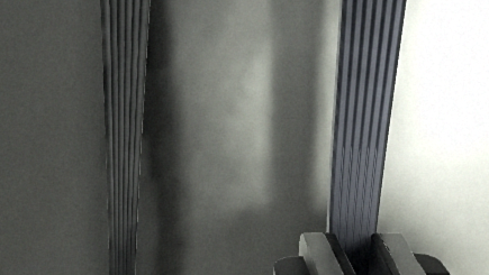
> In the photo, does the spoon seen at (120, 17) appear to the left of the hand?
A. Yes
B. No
A
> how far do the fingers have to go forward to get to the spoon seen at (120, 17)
0.024m
